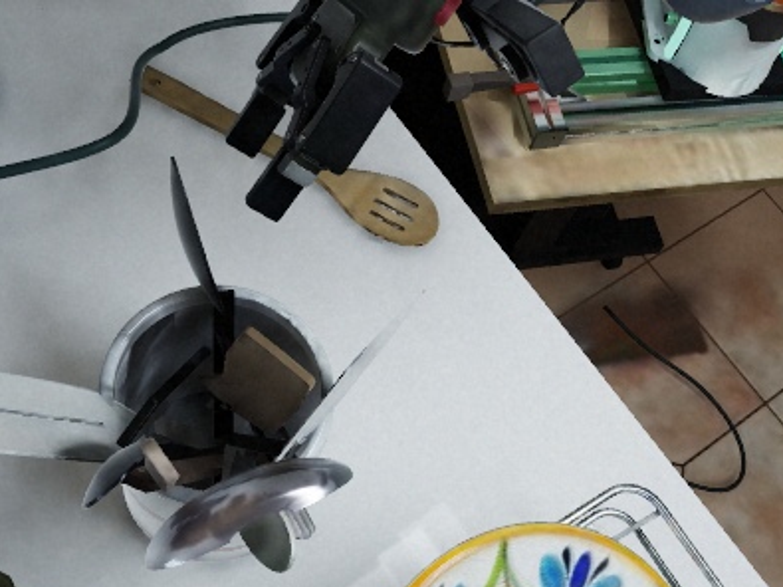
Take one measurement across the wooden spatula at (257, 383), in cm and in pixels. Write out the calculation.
Physical span: about 4.9 cm
Edge pixels: (226, 357), (294, 414)
Apparent span = sqrt((294 - 226)^2 + (414 - 357)^2) = 89 px
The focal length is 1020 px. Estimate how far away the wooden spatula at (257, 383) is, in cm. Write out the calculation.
Distance = focal length * physical span / apparent span = 1020 * 4.9 / 89 = 56.2 cm
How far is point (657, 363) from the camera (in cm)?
200.9
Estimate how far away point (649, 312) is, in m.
2.058
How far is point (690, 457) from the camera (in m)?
1.934
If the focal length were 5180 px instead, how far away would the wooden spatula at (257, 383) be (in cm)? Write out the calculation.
Distance = focal length * physical span / apparent span = 5180 * 4.9 / 89 = 285.2 cm
